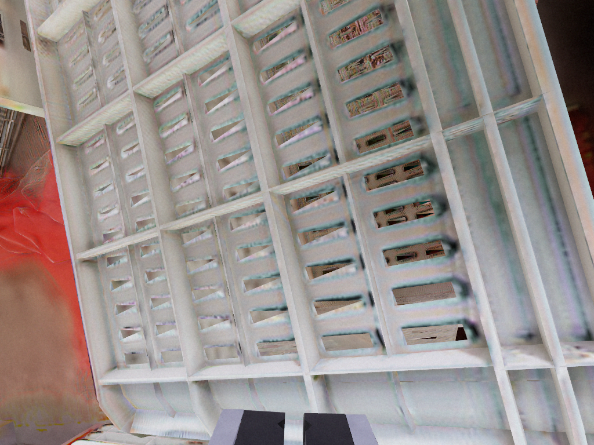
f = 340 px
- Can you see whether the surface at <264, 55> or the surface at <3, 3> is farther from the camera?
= surface at <3, 3>
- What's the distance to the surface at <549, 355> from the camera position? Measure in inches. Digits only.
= 4.4
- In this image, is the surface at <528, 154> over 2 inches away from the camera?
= yes
